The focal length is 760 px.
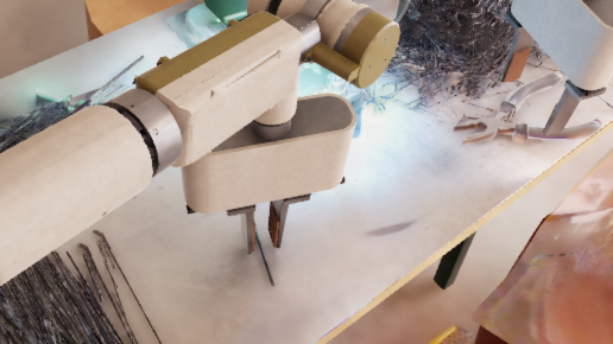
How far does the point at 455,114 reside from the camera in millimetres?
935

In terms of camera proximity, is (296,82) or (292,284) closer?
(296,82)

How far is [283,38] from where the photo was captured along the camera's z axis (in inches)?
18.57

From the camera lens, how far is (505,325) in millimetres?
1180

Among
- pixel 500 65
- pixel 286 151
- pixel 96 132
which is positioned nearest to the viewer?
pixel 96 132

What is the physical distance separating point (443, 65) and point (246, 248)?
1.209ft

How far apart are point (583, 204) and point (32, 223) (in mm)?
990

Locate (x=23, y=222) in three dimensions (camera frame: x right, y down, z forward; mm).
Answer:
(-127, 23, 348)

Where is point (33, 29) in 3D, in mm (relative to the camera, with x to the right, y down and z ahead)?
(-615, -323, 1764)

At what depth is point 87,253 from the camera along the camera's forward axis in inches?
30.44

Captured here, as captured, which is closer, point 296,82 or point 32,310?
point 296,82

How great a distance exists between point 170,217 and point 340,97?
246 mm

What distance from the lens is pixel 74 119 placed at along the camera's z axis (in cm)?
39.0

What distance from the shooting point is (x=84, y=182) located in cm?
37.1

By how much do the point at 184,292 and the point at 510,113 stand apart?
455 mm

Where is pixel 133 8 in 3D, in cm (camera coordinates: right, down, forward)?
(-31.4, -29.7, 141.2)

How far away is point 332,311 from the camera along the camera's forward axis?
0.754 meters

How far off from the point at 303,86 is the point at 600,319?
0.579 meters

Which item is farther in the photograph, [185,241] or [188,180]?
[185,241]

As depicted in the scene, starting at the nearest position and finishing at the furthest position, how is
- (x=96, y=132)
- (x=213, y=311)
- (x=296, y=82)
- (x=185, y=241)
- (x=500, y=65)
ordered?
(x=96, y=132) < (x=296, y=82) < (x=213, y=311) < (x=185, y=241) < (x=500, y=65)

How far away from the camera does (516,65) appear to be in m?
0.910

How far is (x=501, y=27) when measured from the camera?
3.301 feet

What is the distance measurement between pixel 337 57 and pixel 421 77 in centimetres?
48.9
